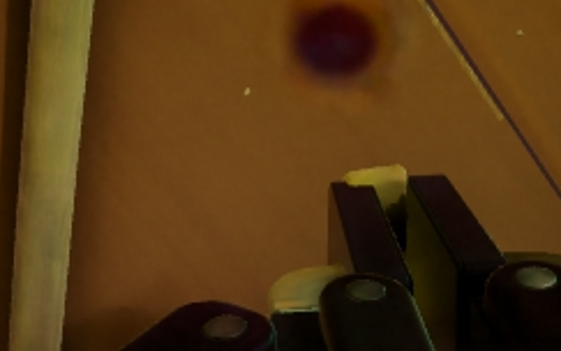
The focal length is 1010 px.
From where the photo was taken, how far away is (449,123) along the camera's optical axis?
0.234m

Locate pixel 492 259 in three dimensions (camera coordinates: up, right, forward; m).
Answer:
(-0.011, 0.028, 0.137)

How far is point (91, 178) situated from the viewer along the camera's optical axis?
0.754ft

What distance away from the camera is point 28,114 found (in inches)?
8.29

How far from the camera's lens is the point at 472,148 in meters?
0.238

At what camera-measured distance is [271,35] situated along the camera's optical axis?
221 mm

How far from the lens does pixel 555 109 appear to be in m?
0.236

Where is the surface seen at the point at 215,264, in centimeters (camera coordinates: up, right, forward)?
(-2.1, -1.6, 24.2)

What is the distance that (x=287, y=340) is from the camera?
0.408 ft

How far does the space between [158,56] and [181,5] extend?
1.2cm

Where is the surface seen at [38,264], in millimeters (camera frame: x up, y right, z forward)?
(-20, -54, 222)

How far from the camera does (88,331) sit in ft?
0.804

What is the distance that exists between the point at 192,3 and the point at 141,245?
0.059m

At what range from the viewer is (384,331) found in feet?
0.378

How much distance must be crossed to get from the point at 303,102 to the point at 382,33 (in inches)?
0.91
